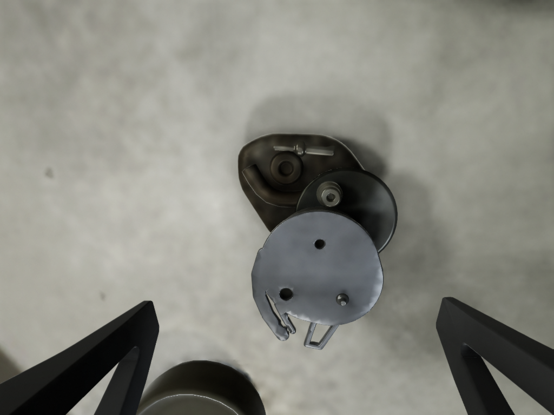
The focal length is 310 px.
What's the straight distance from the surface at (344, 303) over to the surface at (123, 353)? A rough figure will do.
3 in.
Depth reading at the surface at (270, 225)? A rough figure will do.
6 in.
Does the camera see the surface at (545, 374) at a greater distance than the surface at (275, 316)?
No.
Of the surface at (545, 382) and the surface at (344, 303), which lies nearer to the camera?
The surface at (545, 382).
